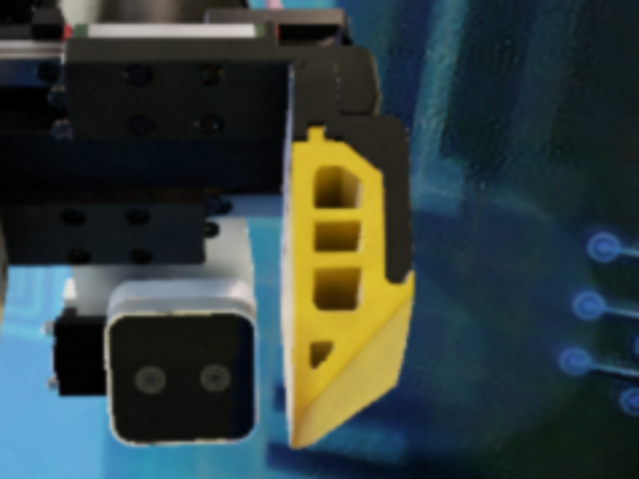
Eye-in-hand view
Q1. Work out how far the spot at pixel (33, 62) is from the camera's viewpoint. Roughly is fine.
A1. 0.28 metres

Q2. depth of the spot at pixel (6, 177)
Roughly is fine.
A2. 0.30 metres

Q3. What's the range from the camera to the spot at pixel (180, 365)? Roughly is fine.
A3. 0.34 metres

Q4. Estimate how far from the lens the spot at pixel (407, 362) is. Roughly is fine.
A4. 0.73 metres

